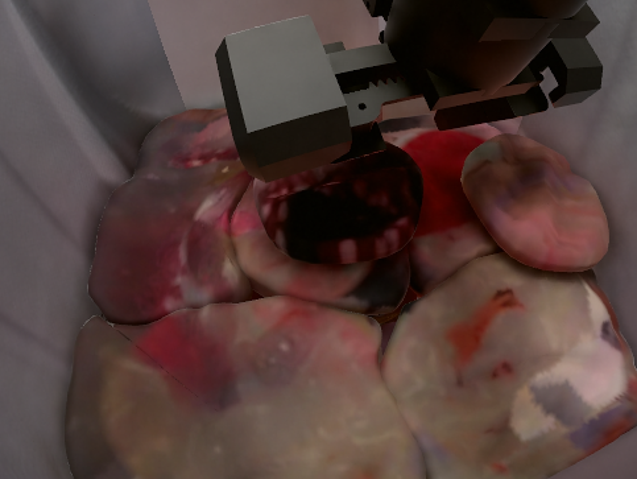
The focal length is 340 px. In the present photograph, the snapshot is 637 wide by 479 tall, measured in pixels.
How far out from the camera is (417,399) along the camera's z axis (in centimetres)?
15.8

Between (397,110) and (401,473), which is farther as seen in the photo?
(397,110)

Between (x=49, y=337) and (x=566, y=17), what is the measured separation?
26.9 cm

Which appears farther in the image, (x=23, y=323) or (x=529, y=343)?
(x=529, y=343)

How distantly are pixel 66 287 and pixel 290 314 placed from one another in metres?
0.146

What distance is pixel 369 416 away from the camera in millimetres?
154

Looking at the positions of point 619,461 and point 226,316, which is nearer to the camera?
point 619,461

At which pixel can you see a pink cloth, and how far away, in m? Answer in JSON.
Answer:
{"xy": [542, 230], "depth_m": 0.166}

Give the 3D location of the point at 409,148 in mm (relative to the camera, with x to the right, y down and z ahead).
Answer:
(75, -75, 264)

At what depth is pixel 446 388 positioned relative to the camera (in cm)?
15.9

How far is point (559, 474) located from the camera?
0.327 feet

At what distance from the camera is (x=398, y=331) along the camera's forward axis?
181 millimetres

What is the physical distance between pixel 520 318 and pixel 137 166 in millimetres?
327

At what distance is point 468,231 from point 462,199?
0.089 ft

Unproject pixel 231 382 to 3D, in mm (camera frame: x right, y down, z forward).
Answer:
(-50, 80, 174)

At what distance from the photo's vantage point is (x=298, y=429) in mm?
156

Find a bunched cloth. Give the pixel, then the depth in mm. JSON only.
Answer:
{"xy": [505, 400], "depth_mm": 147}

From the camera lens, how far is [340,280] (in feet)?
0.668

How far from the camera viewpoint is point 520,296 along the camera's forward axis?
179 millimetres
